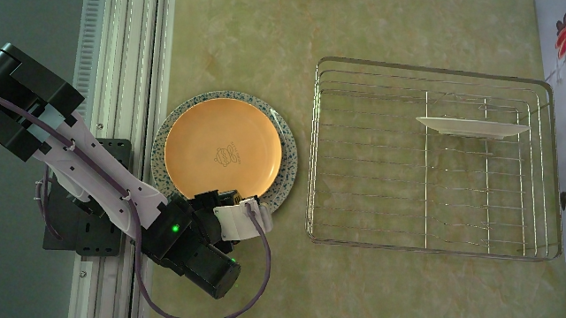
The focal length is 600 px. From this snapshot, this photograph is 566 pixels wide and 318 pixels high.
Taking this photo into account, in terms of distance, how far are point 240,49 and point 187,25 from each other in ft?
0.355

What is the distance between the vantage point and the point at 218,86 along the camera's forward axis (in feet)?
3.593

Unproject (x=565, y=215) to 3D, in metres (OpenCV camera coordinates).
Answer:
(0.489, 0.097, 1.047)

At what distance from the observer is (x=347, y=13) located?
1156 mm

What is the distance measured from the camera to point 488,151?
109.1 cm

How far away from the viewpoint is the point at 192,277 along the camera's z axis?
2.671ft

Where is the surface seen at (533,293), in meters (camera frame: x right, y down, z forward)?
(0.423, 0.228, 1.020)

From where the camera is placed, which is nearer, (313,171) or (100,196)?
(100,196)

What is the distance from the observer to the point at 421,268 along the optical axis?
3.350 feet

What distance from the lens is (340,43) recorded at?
113.6cm

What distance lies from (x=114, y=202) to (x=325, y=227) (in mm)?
432

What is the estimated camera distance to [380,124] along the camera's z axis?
1.093 m

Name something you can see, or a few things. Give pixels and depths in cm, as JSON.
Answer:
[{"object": "small plate", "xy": [509, 130], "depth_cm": 93.1}, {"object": "silver wire dish rack", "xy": [430, 251], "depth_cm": 92.4}]

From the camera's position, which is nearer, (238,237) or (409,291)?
(238,237)

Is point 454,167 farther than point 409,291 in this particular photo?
Yes

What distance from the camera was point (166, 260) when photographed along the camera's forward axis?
2.727 ft

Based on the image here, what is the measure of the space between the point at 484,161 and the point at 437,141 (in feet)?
0.295

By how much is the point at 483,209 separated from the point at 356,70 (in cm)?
33.8
